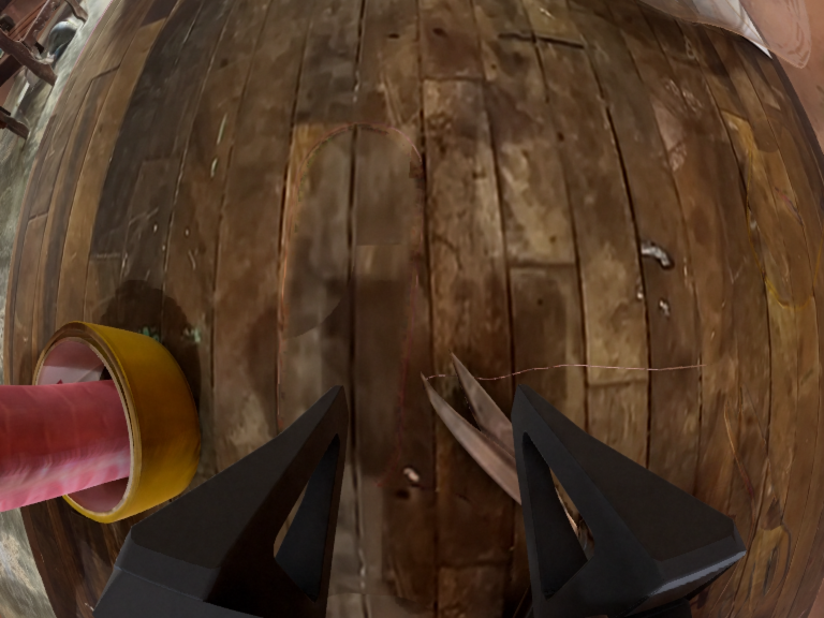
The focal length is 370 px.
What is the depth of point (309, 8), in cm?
19.0
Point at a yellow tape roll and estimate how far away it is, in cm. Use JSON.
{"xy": [168, 440], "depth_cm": 13.1}
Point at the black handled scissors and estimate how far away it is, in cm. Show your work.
Position in the image: (497, 441)
Edge pixels: (462, 445), (503, 412)
Size in pixels = sqrt((503 - 462)**2 + (445 - 412)**2) = 53 px
Real size ~ 2.2 cm
Depth = focal length * real size / size in pixels = 370 * 2.2 / 53 = 15.4 cm
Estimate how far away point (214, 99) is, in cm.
18.2
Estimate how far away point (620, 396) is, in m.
0.154
